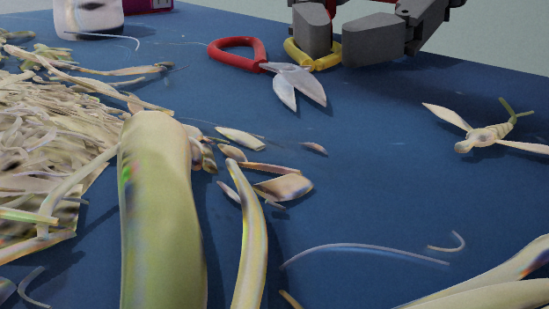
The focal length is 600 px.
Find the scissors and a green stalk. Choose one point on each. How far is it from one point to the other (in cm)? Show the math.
Scissors: at (288, 76), depth ≈ 45.5 cm
Green stalk: at (150, 284), depth ≈ 18.2 cm
Offset across the image ≈ 9.9 cm
Depth offset = 45.5 - 18.2 = 27.3 cm
Distance = sqrt(offset across the image^2 + depth offset^2) = sqrt(9.9^2 + 27.3^2) = 29.0 cm
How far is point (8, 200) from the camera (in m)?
0.256
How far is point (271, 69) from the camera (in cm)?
48.3
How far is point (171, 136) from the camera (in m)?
0.288
